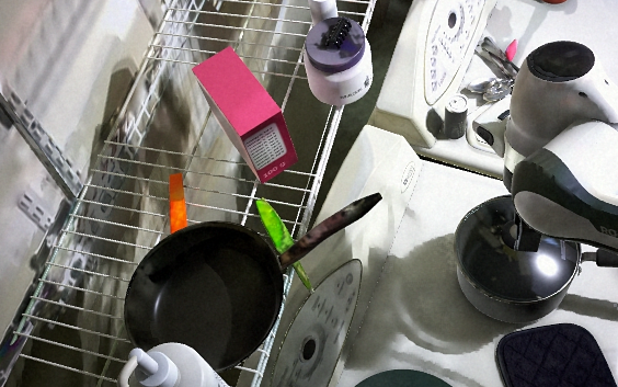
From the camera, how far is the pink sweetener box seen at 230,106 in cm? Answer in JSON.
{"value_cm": 93.3}
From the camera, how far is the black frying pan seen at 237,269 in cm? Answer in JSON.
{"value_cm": 95.8}
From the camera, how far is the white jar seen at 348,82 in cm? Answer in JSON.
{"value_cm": 102.1}
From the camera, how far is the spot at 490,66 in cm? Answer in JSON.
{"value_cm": 143.9}
